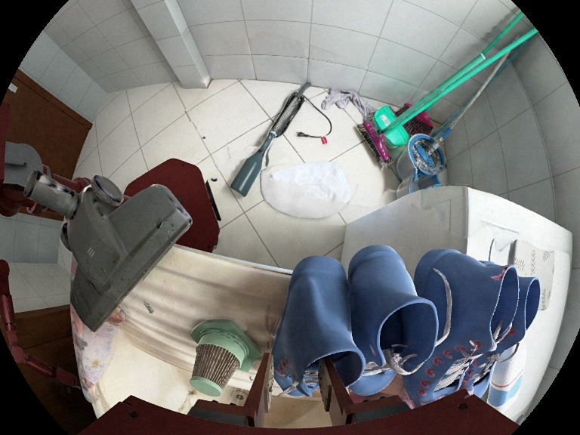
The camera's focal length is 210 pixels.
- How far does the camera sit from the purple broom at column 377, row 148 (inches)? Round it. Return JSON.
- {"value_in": 43}
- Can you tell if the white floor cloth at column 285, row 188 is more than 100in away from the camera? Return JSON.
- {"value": false}
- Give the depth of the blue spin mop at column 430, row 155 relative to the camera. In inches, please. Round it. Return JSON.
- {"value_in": 38}
